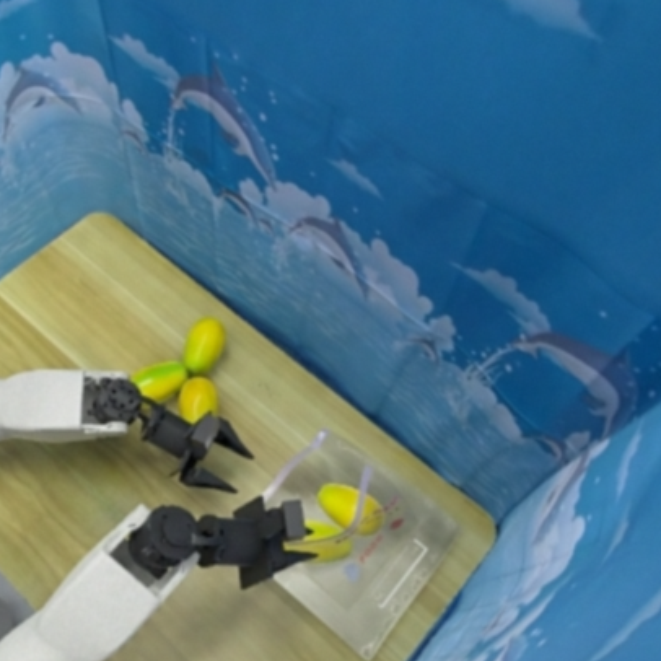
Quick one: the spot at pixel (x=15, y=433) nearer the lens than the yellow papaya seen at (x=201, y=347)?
yes
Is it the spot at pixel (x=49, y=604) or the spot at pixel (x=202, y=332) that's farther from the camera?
the spot at pixel (x=202, y=332)
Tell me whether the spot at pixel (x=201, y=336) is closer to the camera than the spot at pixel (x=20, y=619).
yes
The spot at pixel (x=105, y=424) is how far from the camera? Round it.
91 centimetres
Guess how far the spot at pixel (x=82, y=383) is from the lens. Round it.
89 centimetres
